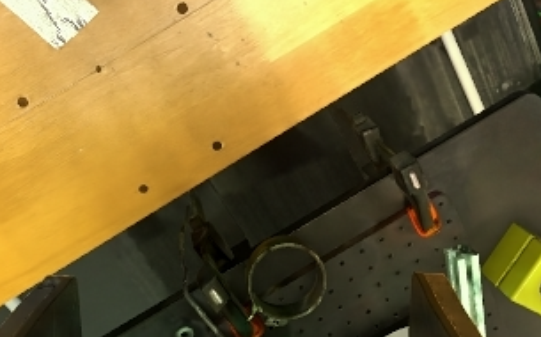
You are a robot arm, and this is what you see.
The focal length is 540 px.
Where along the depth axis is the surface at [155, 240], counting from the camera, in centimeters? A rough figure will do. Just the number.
150
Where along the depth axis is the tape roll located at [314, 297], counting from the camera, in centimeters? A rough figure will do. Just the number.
59
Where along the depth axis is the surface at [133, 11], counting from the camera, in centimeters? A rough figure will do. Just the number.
45
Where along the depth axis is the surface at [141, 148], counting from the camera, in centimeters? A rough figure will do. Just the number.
50
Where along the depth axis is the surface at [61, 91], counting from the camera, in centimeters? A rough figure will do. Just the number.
47
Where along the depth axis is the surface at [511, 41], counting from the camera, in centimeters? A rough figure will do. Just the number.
152
